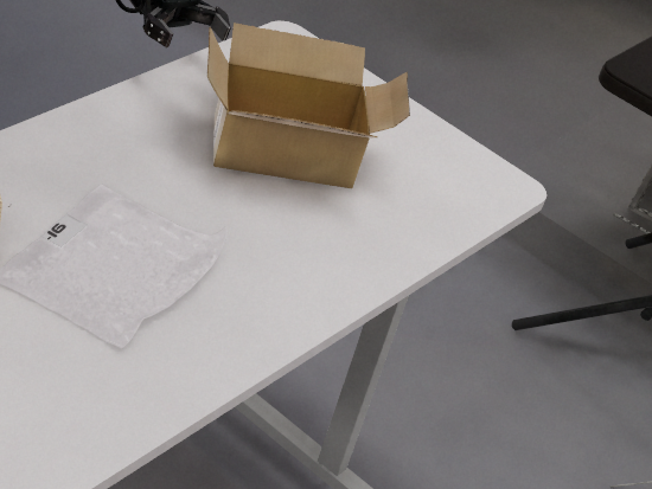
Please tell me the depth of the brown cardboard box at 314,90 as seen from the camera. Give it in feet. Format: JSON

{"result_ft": 8}

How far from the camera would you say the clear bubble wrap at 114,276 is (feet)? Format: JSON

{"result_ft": 7}

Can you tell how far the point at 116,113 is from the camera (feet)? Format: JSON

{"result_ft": 8}

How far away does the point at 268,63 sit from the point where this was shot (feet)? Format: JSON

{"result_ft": 8}

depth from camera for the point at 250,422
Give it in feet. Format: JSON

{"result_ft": 10}

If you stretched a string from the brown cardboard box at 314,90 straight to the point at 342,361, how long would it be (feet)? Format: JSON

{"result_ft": 3}

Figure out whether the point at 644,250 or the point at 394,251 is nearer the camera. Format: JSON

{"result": "point at 394,251"}

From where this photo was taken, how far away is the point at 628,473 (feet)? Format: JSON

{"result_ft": 10}

